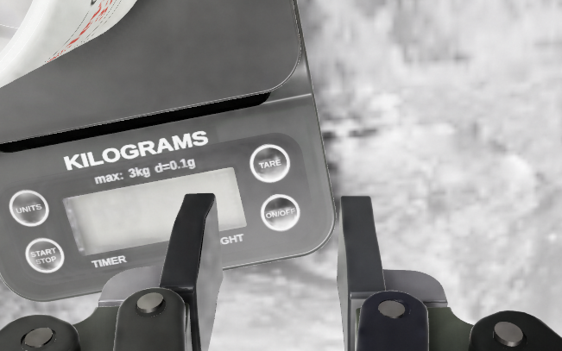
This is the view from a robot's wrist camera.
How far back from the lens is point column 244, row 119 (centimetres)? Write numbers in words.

Twenty-four centimetres.

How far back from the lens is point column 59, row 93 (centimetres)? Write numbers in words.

Twenty-two centimetres.

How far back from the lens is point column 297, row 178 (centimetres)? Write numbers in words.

Twenty-four centimetres.

